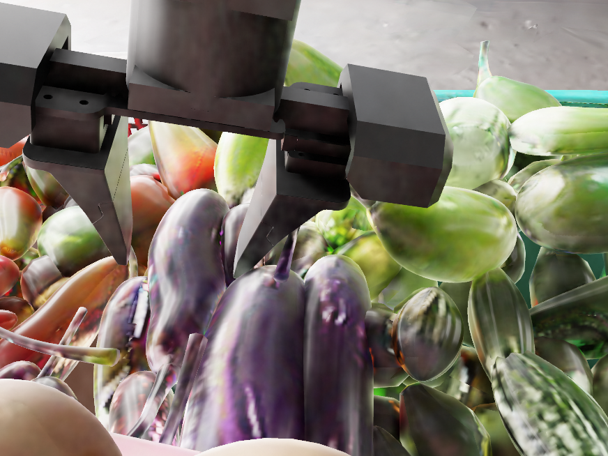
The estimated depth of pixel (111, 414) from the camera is 28.2 centimetres.
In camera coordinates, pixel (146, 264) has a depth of 43.8 centimetres.
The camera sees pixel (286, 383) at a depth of 26.3 centimetres.
